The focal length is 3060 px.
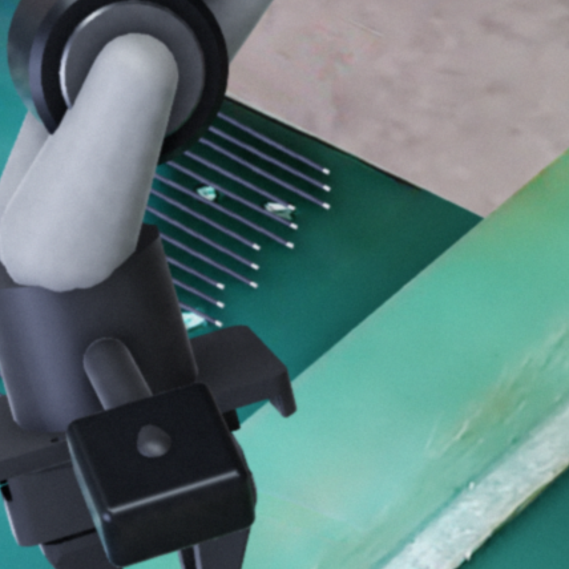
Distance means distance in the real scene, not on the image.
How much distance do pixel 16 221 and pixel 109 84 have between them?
0.052 meters

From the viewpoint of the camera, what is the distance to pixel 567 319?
1.103 meters

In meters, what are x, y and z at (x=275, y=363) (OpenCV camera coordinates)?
(-0.003, 0.023, 0.910)

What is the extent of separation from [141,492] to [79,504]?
78mm

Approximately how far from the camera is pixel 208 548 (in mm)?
909

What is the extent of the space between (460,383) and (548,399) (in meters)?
0.032

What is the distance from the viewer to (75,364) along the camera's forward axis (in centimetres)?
88.9

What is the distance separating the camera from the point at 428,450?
1.070m

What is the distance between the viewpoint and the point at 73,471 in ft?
2.921

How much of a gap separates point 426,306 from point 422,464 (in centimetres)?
7.1

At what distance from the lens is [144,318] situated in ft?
2.932

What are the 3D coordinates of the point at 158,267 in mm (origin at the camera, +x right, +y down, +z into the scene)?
(-37, -5, 901)

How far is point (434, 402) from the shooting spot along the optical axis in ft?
3.556

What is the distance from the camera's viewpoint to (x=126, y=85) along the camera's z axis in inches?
33.81

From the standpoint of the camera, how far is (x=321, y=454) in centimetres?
107.3

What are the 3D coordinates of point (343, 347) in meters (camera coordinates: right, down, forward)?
(0.021, 0.023, 1.103)

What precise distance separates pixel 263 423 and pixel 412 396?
0.054 m
